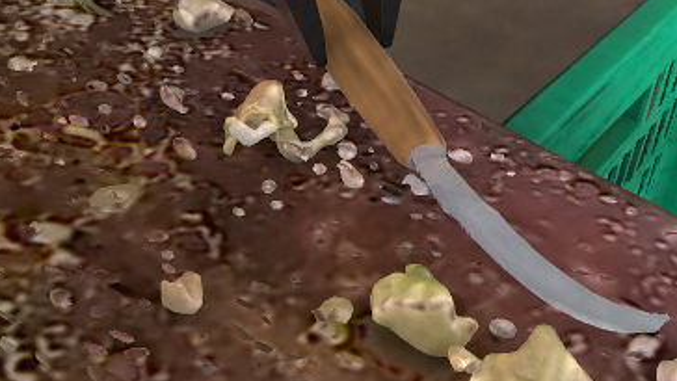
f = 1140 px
**In terms of distance to the camera, which is greater: the small floret at (432,320) or the curved steel knife at (350,52)?
A. the curved steel knife
B. the small floret**
A

**Could you estimate how far the point at (605,78) is from the camera?
A. 1260 millimeters
B. 498 millimeters
C. 792 millimeters**
B

**Give an estimate of the distance between the small floret at (432,320) and the point at (605,78).
A. 102 millimeters
B. 50 millimeters
C. 206 millimeters**
C

